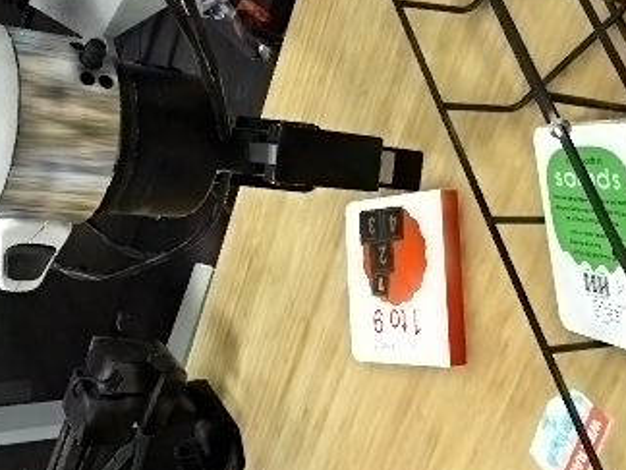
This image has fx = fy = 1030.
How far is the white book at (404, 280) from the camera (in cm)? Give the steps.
Actual size: about 9.8 cm
Endpoints: (400, 195), (409, 363)
Size in the image = sqrt((409 - 400)^2 + (363 - 195)^2) = 168 px
Distance from the camera = focal length * actual size / size in the image = 1030 * 9.8 / 168 = 60.1 cm
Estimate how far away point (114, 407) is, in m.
0.733
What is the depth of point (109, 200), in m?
0.478
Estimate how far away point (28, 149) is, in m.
0.434
